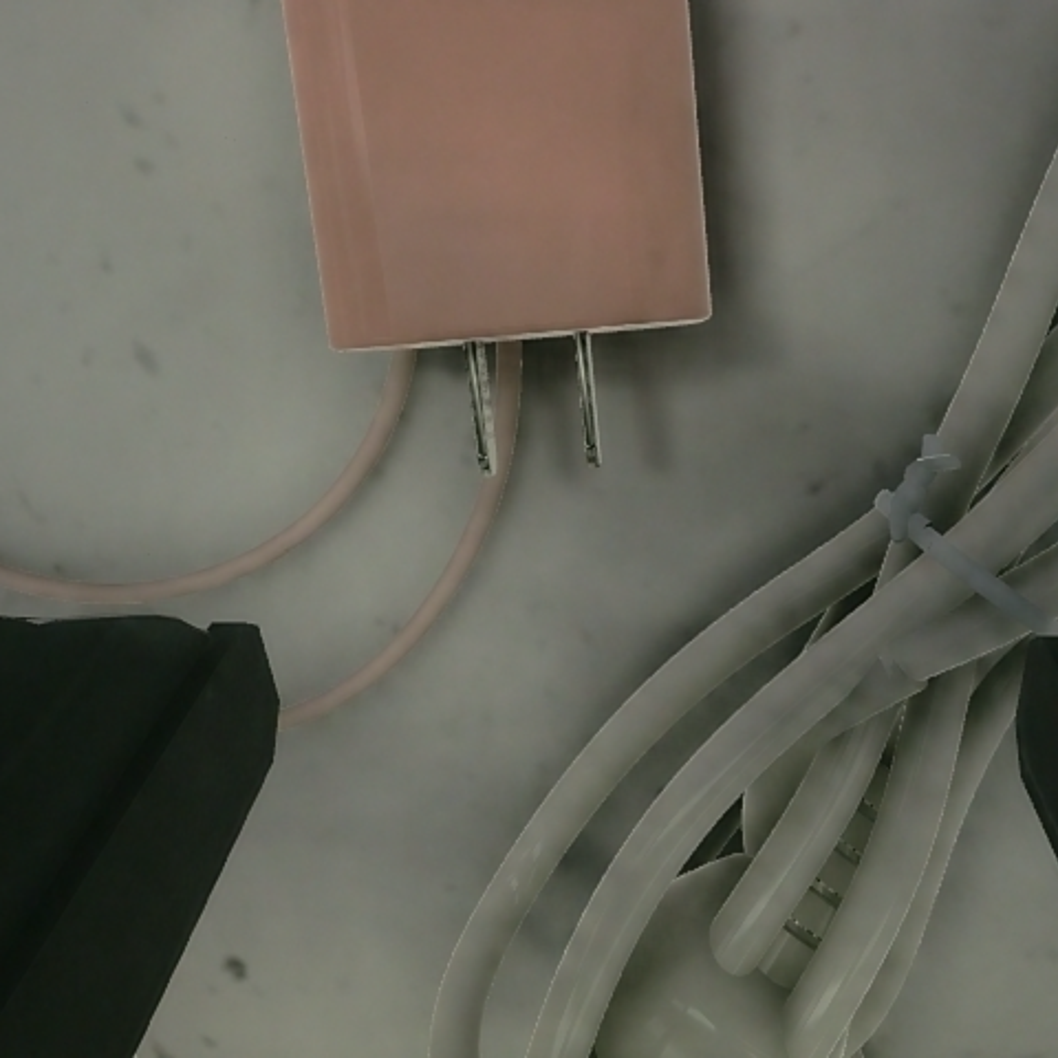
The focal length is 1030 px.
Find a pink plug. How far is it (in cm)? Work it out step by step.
Pixel: (578, 106)
Edge pixels: (315, 244), (703, 215)
Size in the image = √((703 - 315)² + (244 - 215)²) = 389 px
Real size ≈ 4.1 cm
Distance from the camera = focal length × real size / size in the image = 1030 × 4.1 / 389 = 10.9 cm
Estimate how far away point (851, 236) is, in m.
0.129
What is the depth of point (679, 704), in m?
0.124
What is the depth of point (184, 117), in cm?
14.0
